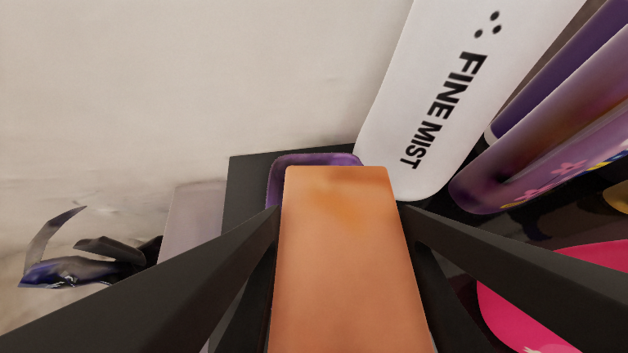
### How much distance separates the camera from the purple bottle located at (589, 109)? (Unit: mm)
90 mm

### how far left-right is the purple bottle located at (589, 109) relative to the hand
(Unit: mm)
112 mm right

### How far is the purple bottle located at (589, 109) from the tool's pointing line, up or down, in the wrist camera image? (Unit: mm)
41 mm up

